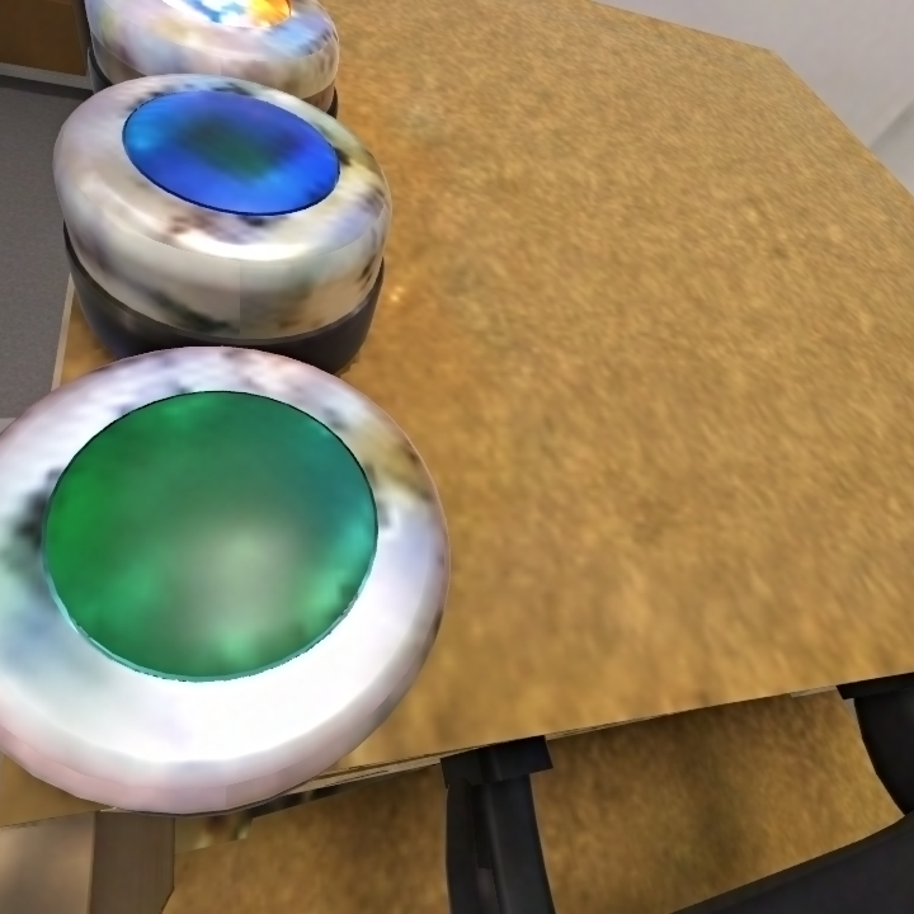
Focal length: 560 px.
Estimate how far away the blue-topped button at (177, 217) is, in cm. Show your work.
Physical size ≈ 6.3 cm
Opposite edges: (61, 209), (389, 233)
Size in pixels = sqrt((389 - 61)^2 + (233 - 209)^2) = 329 px
Depth = focal length * physical size / size in pixels = 560 * 6.3 / 329 = 10.7 cm
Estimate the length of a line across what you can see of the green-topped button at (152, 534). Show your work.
Physical size ≈ 6.4 cm
Opposite edges: (36, 402), (345, 755)
Size in pixels = sqrt((345 - 36)^2 + (755 - 402)^2) = 469 px
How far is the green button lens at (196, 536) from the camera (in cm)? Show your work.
Physical size ≈ 4.1 cm
Opposite edges: (47, 536), (374, 536)
Size in pixels = 374 - 47 = 327 px
Depth = focal length * physical size / size in pixels = 560 * 4.1 / 327 = 7.0 cm
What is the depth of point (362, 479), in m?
0.09
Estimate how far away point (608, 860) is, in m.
0.31
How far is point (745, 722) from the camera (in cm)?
37.5
